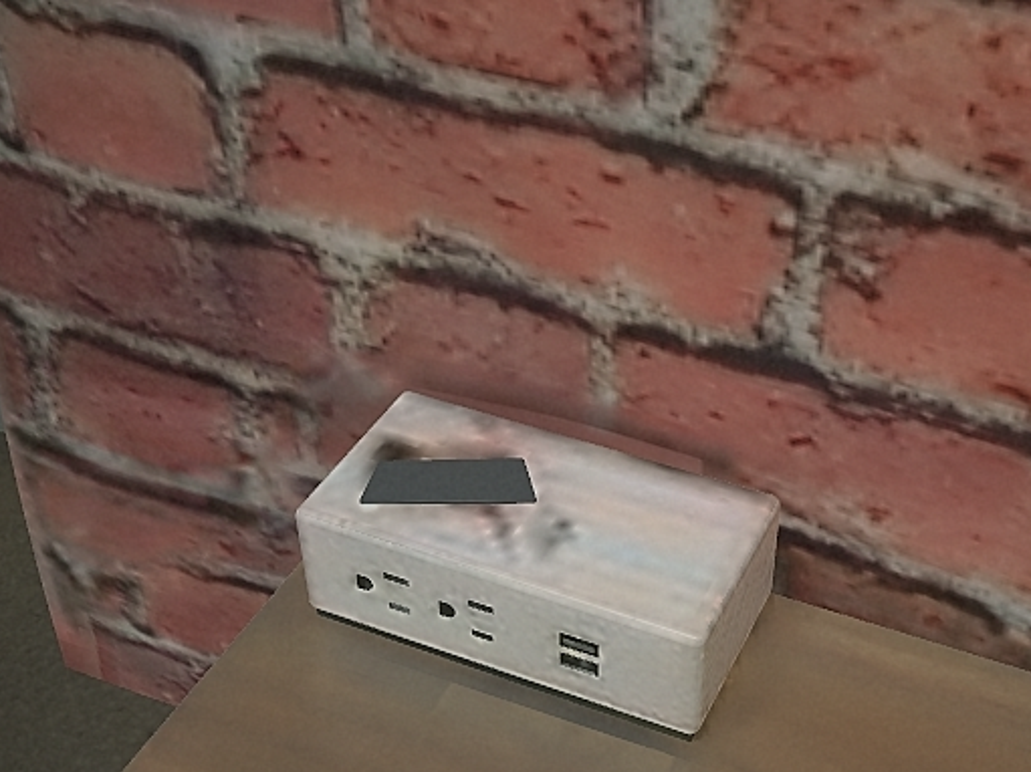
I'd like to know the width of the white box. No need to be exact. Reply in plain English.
In reality, the white box is 3 in wide.
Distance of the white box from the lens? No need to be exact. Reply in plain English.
The white box appears at a camera distance of 19 in.
